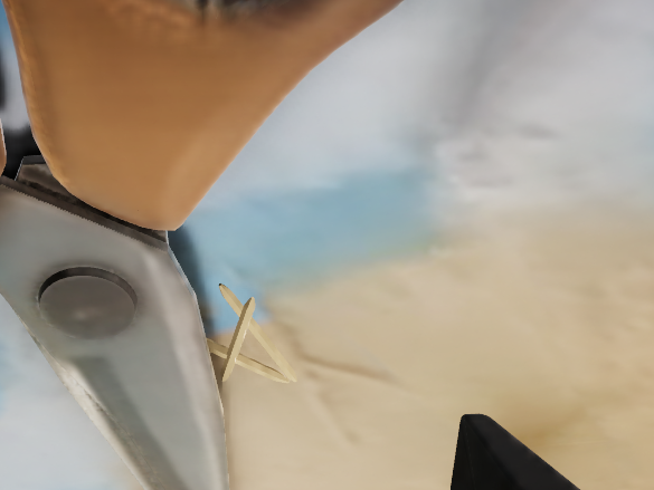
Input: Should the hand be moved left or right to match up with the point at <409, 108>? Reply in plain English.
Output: From what I can see, right.
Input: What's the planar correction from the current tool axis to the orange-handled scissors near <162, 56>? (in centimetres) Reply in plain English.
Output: Shift 0.6 cm left and 4.7 cm up.
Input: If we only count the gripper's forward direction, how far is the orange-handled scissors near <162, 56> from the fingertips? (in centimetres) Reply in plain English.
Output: 1.0 cm more.
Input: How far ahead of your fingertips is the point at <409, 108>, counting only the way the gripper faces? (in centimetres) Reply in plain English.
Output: Around 2.7 cm to go.
